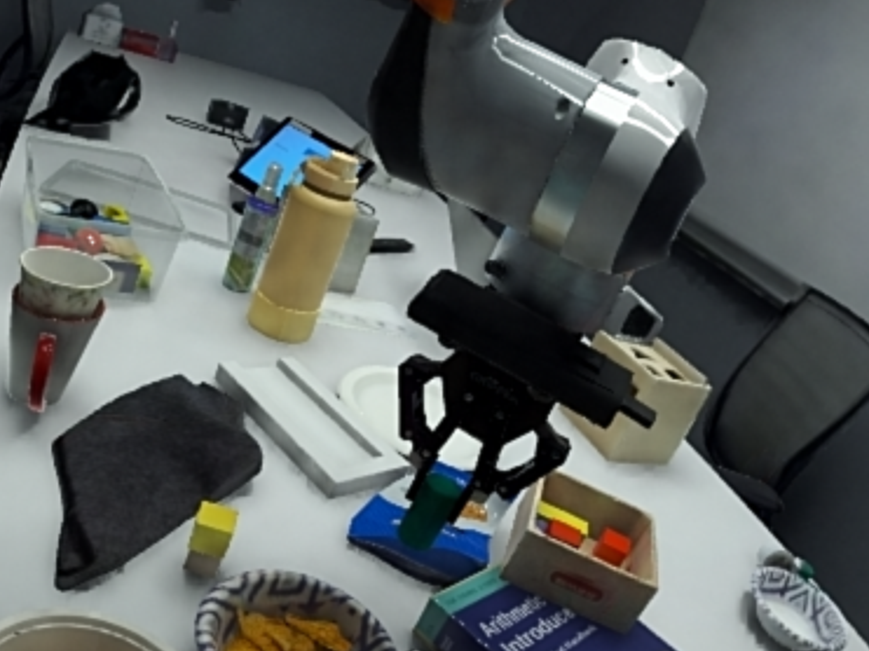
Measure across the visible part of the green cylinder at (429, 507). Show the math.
Real span ≈ 6.2 cm
Edges: (410, 547), (446, 475)
Span in pixels = √((446 − 410)² + (547 − 475)²) = 80 px
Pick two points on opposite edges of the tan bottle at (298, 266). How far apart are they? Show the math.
Real span ≈ 21.1 cm
Edges: (272, 339), (327, 189)
Span in pixels = √((327 − 272)² + (339 − 189)²) = 160 px
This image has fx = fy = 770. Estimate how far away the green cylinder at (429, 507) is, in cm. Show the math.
Distance from the camera = focal length × real span ÷ span in pixels = 770 × 6.2 ÷ 80 = 59.7 cm
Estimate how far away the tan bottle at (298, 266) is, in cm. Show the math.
Distance from the camera = focal length × real span ÷ span in pixels = 770 × 21.1 ÷ 160 = 101.5 cm
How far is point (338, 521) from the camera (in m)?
0.724
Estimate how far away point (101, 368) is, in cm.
80.1
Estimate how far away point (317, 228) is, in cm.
95.0
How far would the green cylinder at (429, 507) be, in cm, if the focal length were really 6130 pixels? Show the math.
Distance from the camera = focal length × real span ÷ span in pixels = 6130 × 6.2 ÷ 80 = 475.1 cm
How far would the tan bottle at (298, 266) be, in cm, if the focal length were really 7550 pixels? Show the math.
Distance from the camera = focal length × real span ÷ span in pixels = 7550 × 21.1 ÷ 160 = 995.7 cm
